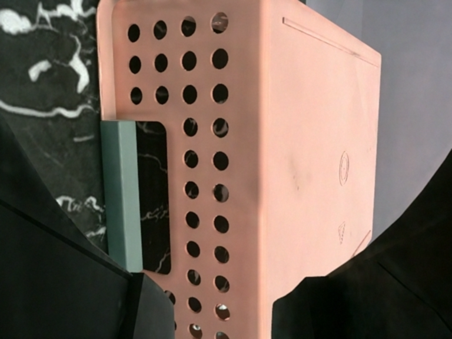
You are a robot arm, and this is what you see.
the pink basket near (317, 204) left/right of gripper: right
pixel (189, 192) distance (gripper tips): 16.0 centimeters
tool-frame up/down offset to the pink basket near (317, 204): 2.5 centimeters down
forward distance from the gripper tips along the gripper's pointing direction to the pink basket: 12.6 centimeters
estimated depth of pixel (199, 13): 16.3 centimeters
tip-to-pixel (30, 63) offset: 8.2 centimeters to the left / 5.7 centimeters up / 7.4 centimeters forward
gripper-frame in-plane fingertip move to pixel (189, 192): 2.6 centimeters to the left / 2.8 centimeters down
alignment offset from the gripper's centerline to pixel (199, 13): 1.3 centimeters to the left / 7.8 centimeters up
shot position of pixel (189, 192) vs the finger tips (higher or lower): higher
